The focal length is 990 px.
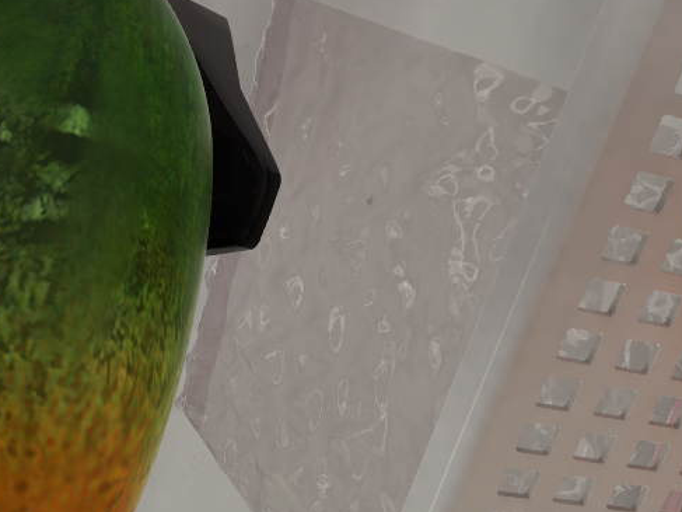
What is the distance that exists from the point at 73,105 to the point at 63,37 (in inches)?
0.42

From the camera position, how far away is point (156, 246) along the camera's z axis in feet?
0.474

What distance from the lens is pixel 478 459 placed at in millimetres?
209

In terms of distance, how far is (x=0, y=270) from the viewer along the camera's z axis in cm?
12.9

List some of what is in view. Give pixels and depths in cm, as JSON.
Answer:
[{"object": "white plastic basket", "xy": [516, 317], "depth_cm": 19.6}]

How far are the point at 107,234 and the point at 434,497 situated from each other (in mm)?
107

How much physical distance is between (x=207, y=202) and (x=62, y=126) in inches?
1.24

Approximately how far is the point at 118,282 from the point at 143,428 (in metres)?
0.023

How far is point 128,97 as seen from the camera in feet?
0.474

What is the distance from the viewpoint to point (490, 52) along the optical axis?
370mm

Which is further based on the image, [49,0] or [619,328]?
[619,328]

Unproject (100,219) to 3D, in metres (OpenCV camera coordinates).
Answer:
(-0.034, -0.005, 0.137)

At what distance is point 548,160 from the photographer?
7.45 inches

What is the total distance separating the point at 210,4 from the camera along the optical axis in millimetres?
592

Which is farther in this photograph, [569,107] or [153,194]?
[569,107]

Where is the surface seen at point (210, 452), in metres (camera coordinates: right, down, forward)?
(-0.073, 0.110, 0.553)

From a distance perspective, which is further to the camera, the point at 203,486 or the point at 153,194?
the point at 203,486

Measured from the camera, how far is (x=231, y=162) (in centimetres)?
17.8
